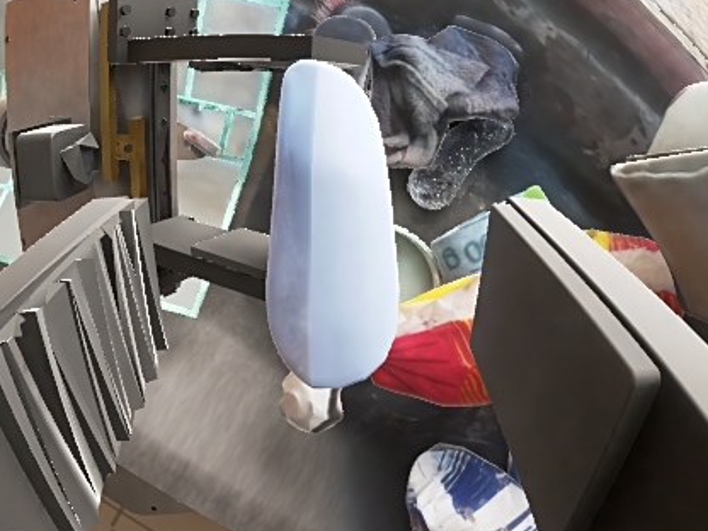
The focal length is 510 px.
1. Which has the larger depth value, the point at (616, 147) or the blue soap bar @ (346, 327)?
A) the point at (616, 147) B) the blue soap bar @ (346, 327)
A
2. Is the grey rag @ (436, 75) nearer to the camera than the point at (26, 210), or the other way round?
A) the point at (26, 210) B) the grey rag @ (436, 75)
A
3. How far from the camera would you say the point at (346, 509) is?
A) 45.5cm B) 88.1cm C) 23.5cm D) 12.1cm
A
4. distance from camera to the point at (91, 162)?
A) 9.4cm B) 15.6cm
B
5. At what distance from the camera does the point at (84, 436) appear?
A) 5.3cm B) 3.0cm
A
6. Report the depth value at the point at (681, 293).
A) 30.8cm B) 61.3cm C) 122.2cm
A
